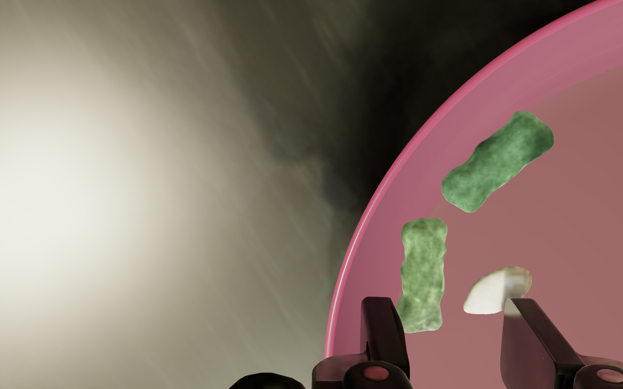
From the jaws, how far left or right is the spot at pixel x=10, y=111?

Left 11.0 cm

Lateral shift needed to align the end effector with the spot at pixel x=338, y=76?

Left 2.8 cm

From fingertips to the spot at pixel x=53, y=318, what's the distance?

10.5 cm

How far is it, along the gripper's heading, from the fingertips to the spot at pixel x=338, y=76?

1.0 cm

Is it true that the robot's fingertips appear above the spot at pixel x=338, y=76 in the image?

No

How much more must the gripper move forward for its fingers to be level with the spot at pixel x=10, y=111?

1.0 cm

